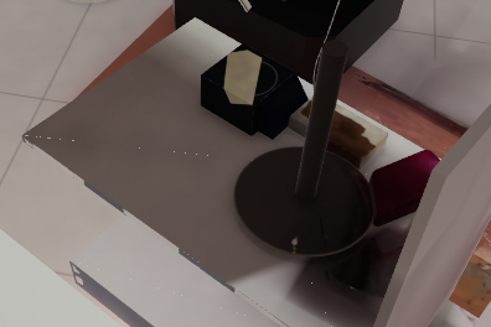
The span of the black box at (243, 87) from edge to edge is 17.5 centimetres.
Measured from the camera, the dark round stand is 110.7 centimetres away.
